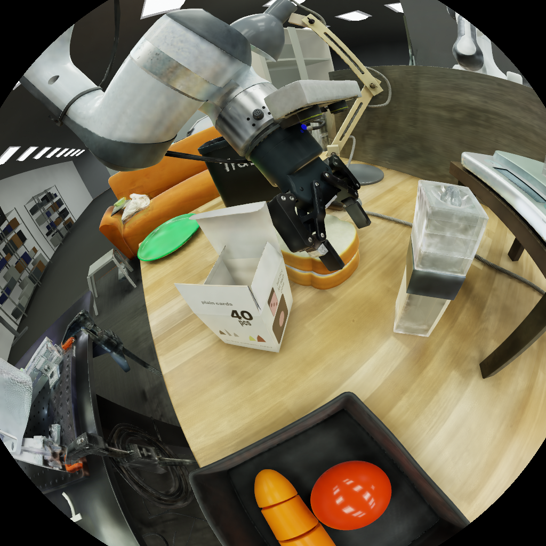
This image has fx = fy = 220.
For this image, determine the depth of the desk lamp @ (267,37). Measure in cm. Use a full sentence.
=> The desk lamp @ (267,37) appears at a camera distance of 26.4 cm.
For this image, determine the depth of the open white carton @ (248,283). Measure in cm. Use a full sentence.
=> The open white carton @ (248,283) appears at a camera distance of 27.0 cm.
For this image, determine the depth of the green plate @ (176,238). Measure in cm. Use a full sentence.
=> The green plate @ (176,238) appears at a camera distance of 46.0 cm.
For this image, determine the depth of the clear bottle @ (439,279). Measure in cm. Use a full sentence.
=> The clear bottle @ (439,279) appears at a camera distance of 13.6 cm.
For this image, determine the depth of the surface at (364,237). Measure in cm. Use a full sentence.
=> The surface at (364,237) appears at a camera distance of 32.9 cm.
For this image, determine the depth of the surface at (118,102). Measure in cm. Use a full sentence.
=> The surface at (118,102) appears at a camera distance of 10.8 cm.
